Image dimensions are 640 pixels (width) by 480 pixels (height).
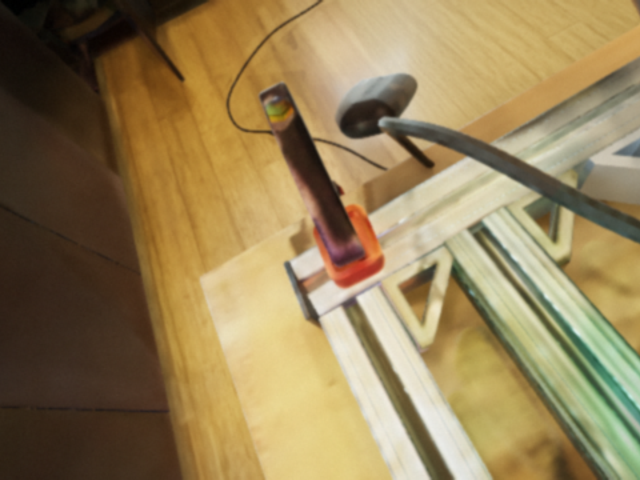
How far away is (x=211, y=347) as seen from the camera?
107.1 cm

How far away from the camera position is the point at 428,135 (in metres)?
0.119

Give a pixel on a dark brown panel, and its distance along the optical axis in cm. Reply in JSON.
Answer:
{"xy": [18, 46], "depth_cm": 116.4}

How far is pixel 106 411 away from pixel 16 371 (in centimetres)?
17.9

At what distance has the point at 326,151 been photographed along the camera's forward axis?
126.2 cm

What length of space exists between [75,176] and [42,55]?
0.503 meters

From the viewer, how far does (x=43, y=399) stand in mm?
653

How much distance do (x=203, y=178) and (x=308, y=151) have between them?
4.118 ft

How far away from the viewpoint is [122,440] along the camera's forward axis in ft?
2.455

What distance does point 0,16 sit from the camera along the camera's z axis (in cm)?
116.1

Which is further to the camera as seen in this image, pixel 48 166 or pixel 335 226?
pixel 48 166

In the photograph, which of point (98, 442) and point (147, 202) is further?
point (147, 202)

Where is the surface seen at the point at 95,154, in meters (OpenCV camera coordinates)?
(-0.705, -0.274, 1.254)

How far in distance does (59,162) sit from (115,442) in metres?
0.724

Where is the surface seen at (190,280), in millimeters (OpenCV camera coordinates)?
(-394, 124, 1189)

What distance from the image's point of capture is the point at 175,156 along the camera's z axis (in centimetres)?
145.0

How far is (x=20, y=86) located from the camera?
1.072 metres

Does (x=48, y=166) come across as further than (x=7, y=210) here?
Yes
